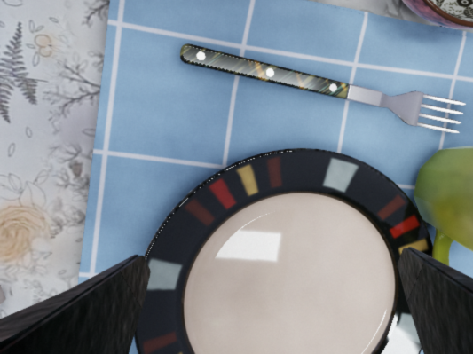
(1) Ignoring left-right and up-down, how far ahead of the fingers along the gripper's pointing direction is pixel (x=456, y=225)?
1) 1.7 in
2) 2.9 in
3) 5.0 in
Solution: 2
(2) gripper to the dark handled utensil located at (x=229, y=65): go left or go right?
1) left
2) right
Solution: 1
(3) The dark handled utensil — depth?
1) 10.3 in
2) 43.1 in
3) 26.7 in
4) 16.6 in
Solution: 1
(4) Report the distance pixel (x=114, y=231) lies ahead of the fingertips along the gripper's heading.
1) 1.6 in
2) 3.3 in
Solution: 2
